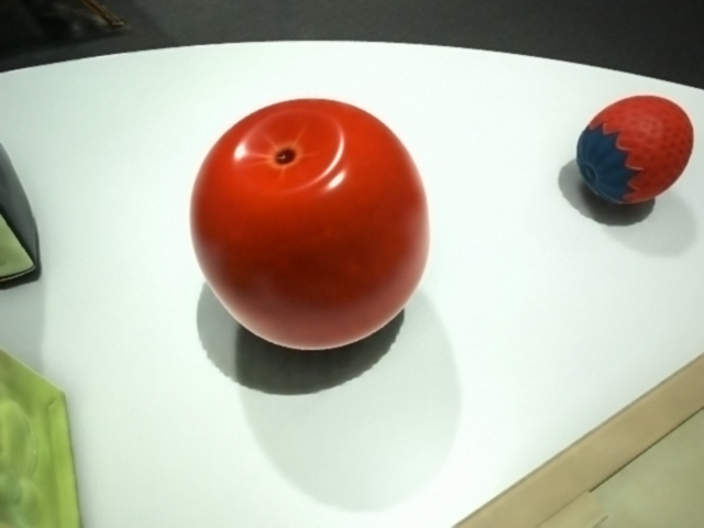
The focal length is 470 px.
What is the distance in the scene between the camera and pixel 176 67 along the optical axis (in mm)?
278

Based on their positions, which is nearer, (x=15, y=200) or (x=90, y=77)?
(x=15, y=200)

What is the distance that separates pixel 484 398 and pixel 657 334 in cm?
7.3

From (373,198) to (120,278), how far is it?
12.4 centimetres

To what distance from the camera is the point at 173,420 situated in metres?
0.158

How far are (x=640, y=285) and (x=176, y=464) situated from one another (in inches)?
7.29

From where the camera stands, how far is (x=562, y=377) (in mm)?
167

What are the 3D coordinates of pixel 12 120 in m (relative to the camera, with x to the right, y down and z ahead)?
(-0.180, -0.076, 0.250)

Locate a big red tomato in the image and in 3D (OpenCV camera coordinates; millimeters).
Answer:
(288,196), at (-16, -17, 118)

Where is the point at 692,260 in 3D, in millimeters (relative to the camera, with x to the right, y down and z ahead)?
(143, -2, 197)

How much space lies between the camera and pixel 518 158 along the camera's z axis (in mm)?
233

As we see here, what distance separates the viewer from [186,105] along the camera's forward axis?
0.258 m

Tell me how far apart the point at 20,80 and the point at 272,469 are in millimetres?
267

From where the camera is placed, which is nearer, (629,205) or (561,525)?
(561,525)

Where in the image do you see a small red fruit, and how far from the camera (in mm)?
(622,141), 188 mm

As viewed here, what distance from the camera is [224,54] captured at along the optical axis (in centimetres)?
28.7

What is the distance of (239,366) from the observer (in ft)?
0.555

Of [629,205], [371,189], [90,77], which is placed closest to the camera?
[371,189]

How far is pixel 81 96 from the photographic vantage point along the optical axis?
262mm
